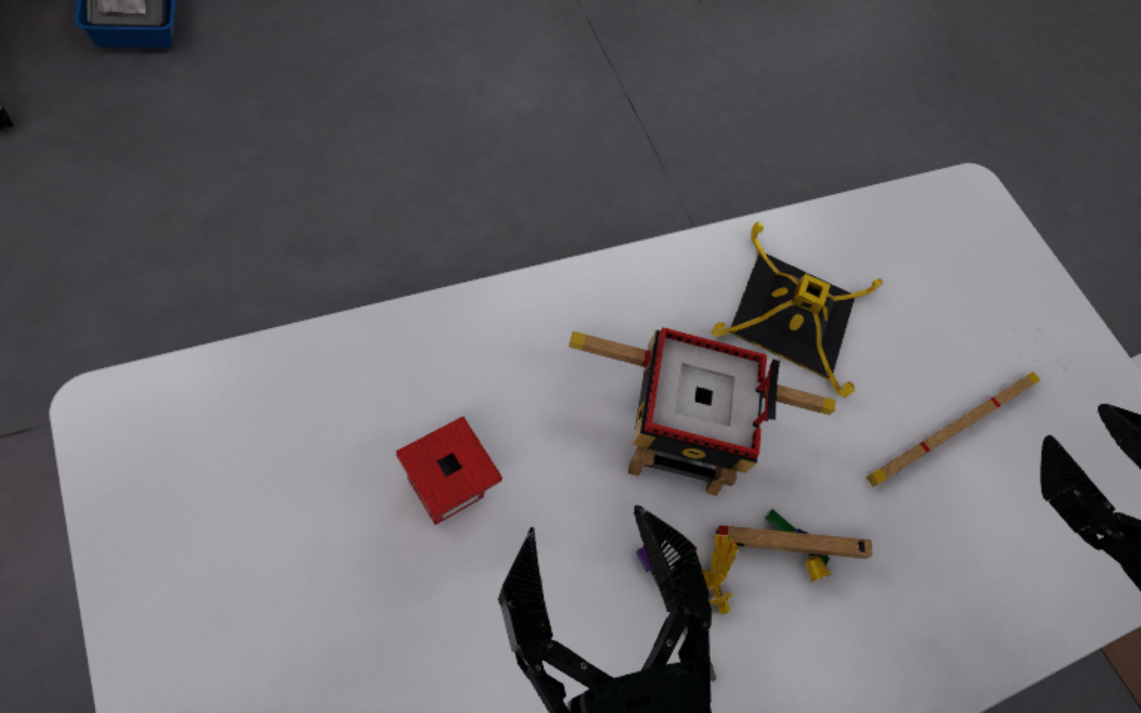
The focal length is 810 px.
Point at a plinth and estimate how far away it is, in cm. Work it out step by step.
Location: (703, 385)
Opposite edges: (642, 384), (775, 418)
Span in pixels = √((775 − 642)² + (418 − 384)²) = 137 px
Actual span ≈ 13.3 cm
Distance = focal length × actual span / span in pixels = 810 × 13.3 / 137 = 78.6 cm
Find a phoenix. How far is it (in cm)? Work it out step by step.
Location: (713, 581)
Opposite edges: (713, 604), (723, 535)
Span in pixels = √((723 − 713)² + (604 − 535)²) = 70 px
Actual span ≈ 6.7 cm
Distance = focal length × actual span / span in pixels = 810 × 6.7 / 70 = 77.5 cm
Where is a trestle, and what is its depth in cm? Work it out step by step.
Location: (725, 479)
Opposite edges: (631, 459), (732, 484)
Span in pixels = √((732 − 631)² + (484 − 459)²) = 104 px
Actual span ≈ 10.2 cm
Distance = focal length × actual span / span in pixels = 810 × 10.2 / 104 = 79.4 cm
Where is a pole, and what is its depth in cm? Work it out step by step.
Location: (626, 349)
Opposite edges: (570, 338), (650, 360)
Span in pixels = √((650 − 570)² + (360 − 338)²) = 83 px
Actual span ≈ 8.3 cm
Distance = focal length × actual span / span in pixels = 810 × 8.3 / 83 = 81.0 cm
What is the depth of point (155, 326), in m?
1.656
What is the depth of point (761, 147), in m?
2.208
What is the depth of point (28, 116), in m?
1.837
